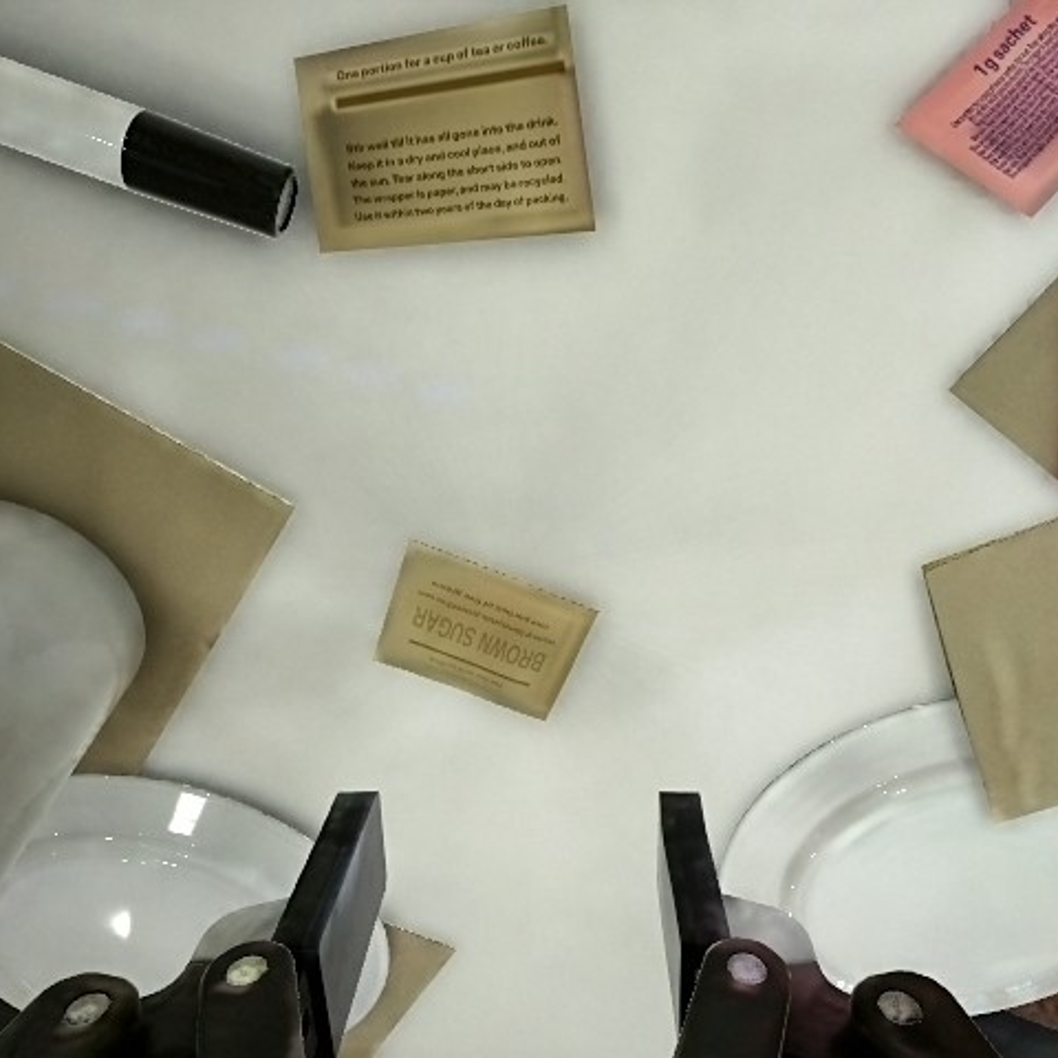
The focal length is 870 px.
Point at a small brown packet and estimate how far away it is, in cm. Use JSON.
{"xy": [446, 173], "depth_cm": 21.3}
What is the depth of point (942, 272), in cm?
22.9
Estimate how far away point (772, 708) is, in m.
0.304
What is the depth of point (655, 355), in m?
0.241
